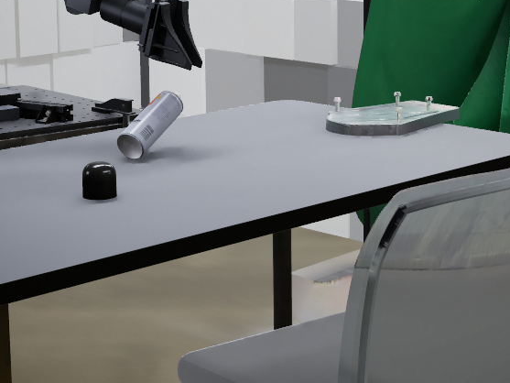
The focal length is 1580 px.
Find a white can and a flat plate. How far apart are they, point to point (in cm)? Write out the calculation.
White can: pixel (165, 113), depth ≈ 272.8 cm
Flat plate: pixel (352, 124), depth ≈ 287.8 cm
Gap across the image ≈ 33.0 cm
Depth gap = 287.8 - 272.8 = 15.0 cm
Straight-line distance = √(gap across the image² + depth gap²) = √(33.0² + 15.0²) = 36.2 cm
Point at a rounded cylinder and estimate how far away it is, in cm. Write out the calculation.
Location: (100, 181)
Opposite edges: (99, 161), (99, 199)
Apparent size = 199 - 161 = 38 px
True size ≈ 5.8 cm
Depth = focal length · true size / apparent size = 1580 · 5.8 / 38 = 241.2 cm
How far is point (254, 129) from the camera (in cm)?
294.7
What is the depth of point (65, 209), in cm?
233.9
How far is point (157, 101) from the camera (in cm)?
274.3
